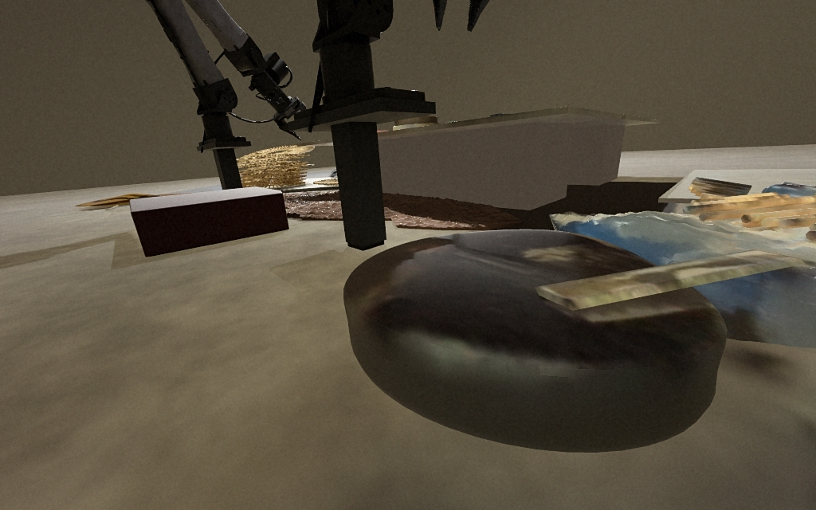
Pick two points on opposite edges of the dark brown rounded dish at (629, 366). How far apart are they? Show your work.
Actual span ≈ 16.3 cm
Opposite edges: (344, 306), (717, 368)
Span in pixels = √((717 − 344)² + (368 − 306)²) = 378 px
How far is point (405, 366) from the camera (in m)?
0.131
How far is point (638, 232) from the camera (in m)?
0.311
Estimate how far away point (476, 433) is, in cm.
12.7
